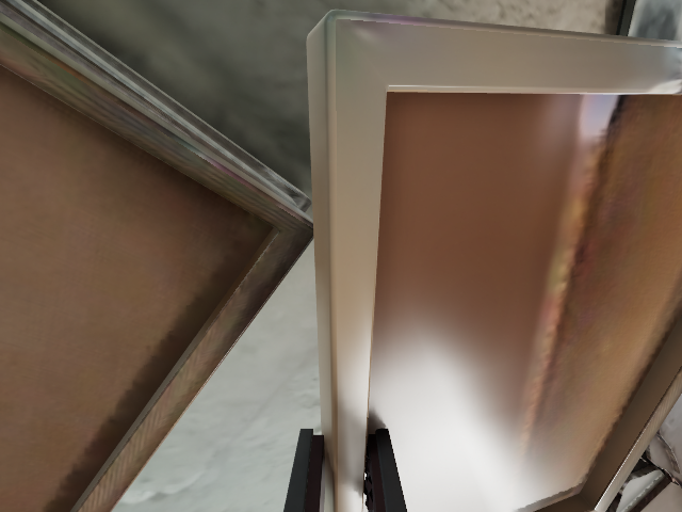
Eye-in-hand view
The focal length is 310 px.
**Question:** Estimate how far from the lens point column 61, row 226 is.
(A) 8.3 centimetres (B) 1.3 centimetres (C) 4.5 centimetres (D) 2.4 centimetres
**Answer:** A

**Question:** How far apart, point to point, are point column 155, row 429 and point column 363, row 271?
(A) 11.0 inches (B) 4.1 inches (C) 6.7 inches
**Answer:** B

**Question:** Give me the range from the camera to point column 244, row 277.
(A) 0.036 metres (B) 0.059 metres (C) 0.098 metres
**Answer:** C

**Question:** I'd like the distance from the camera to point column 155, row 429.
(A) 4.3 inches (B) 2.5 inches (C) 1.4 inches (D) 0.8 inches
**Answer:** A

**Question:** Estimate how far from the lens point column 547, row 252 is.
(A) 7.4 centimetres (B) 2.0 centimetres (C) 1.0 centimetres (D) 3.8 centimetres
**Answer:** A

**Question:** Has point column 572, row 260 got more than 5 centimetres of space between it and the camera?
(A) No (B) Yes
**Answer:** B

